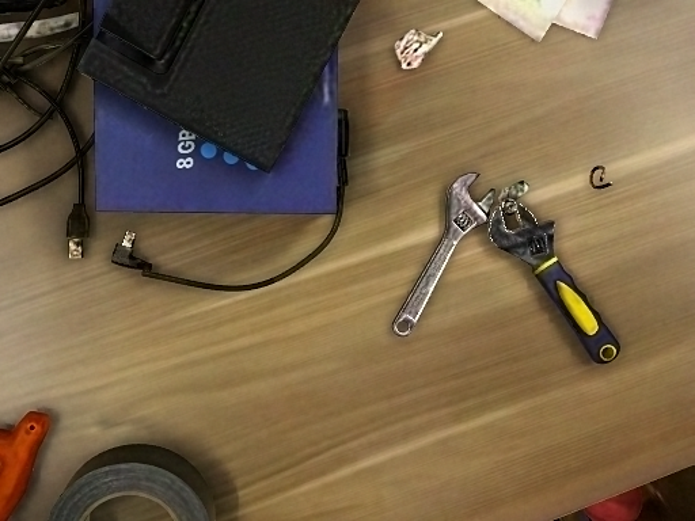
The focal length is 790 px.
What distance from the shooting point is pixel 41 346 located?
63.9cm

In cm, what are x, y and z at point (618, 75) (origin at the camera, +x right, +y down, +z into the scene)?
(23.2, -15.9, 68.0)

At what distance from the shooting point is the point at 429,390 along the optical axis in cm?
68.2

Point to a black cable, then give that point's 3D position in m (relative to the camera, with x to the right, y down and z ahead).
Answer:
(118, 257), at (-0.182, -0.003, 0.632)

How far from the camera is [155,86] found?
1.755 ft

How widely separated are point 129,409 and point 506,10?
455mm

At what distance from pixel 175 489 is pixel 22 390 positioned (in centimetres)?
15.1

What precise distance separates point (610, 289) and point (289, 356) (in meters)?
0.285

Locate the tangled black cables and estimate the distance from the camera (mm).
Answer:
[63,45], 604 mm

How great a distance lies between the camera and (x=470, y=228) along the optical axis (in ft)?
2.181

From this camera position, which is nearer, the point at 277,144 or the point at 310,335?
the point at 277,144

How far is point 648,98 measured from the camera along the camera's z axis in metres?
0.685

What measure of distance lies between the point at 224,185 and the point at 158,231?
10.6 cm

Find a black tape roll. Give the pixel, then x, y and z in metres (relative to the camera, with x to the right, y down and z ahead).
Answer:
(183,502), at (-0.127, 0.188, 0.615)

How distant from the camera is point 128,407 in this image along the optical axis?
0.652 m

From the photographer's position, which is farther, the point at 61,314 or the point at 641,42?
the point at 641,42

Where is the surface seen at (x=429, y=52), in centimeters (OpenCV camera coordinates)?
(6.8, -17.3, 65.8)

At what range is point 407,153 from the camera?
2.175ft

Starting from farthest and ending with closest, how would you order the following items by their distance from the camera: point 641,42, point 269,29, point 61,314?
point 641,42
point 61,314
point 269,29

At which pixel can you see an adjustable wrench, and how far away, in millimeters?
(428,282), 668 millimeters

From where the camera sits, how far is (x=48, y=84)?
62.3cm
